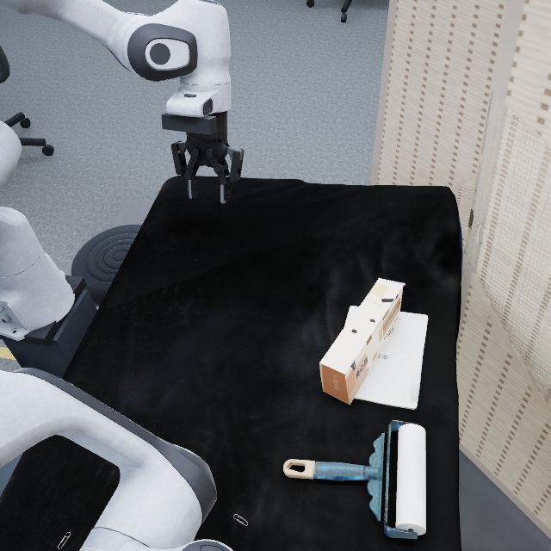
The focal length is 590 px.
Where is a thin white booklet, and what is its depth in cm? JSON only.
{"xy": [397, 353], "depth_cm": 107.3}
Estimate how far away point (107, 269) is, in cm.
169.1
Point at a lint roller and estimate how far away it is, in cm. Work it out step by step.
Position in the image: (413, 442)
Edges: (405, 421), (405, 538)
Apparent size = 538 - 421 = 117 px
Actual size: about 17.3 cm
Distance from the camera = focal length * actual size / apparent size = 590 * 17.3 / 117 = 87.2 cm
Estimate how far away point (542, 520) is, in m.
1.48
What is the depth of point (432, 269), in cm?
120.3
